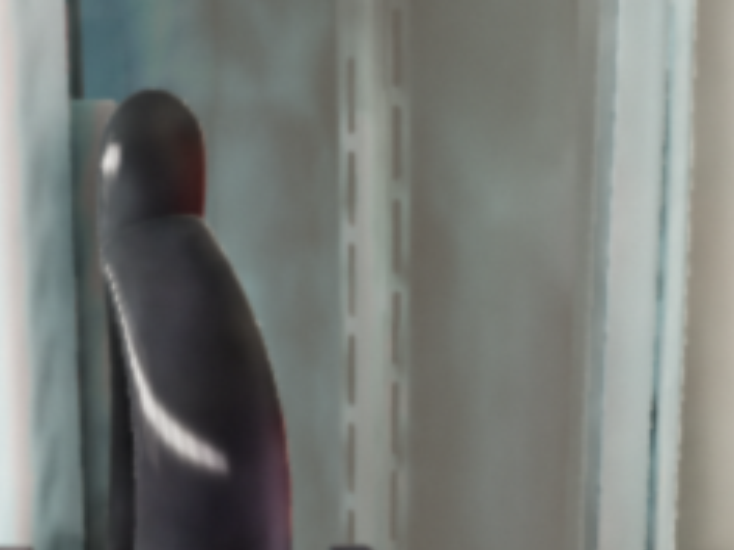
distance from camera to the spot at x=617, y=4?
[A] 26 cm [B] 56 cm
A

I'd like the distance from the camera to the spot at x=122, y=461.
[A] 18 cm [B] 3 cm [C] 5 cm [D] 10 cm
A

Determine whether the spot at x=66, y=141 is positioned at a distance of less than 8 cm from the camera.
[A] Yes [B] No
B

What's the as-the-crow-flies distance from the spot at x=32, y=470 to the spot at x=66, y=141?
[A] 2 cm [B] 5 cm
B

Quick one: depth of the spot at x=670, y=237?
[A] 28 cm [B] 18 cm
A

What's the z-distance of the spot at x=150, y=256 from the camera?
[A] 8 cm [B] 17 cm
B

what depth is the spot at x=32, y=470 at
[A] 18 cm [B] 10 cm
A

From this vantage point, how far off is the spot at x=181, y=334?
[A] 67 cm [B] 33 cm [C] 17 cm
C

